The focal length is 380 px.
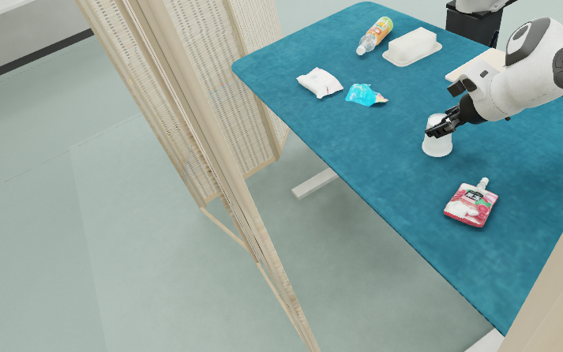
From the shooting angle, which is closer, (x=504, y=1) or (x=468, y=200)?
(x=468, y=200)

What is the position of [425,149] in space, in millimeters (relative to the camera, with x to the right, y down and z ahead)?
(380, -70, 1000)

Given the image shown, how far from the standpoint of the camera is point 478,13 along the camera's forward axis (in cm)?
138.4

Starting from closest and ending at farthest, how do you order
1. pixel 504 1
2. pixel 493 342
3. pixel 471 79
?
1. pixel 471 79
2. pixel 493 342
3. pixel 504 1

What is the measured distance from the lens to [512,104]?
0.72 metres

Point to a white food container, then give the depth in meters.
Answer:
(413,41), 1.288 meters

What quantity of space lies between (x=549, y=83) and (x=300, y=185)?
141.6 centimetres

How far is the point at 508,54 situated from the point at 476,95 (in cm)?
9.2

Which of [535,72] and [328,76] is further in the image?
[328,76]

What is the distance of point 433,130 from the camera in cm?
88.1

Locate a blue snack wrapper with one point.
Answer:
[358,90]

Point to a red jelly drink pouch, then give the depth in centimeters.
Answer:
[470,208], 82.8 centimeters

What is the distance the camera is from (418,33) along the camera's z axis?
131.4cm

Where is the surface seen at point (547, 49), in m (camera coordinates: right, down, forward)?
(0.464, -0.221, 0.657)

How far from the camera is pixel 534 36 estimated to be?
0.69m

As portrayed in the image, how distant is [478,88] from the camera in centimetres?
76.0

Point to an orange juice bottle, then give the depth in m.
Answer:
(385,24), 1.399 m

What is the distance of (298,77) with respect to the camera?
136.6cm

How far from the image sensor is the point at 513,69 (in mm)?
703

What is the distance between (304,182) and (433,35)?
3.174 feet

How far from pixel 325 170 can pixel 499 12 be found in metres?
1.03
